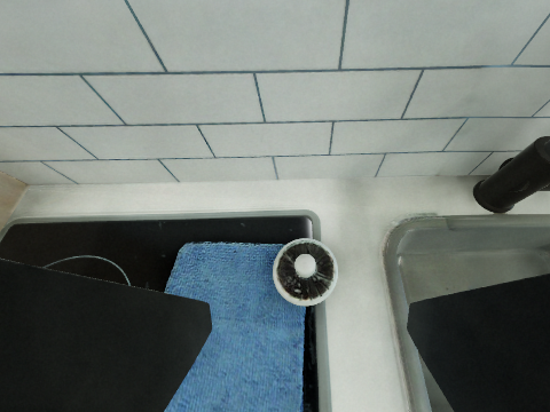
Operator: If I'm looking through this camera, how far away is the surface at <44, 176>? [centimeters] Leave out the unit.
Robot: 25.0
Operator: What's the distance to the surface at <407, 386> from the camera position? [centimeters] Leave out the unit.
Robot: 13.3
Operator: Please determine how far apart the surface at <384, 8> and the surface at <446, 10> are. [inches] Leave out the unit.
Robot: 1.2
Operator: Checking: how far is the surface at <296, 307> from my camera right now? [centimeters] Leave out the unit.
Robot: 15.9
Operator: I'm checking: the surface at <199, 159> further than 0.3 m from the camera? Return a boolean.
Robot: false
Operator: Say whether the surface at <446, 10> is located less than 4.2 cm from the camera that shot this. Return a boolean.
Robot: false
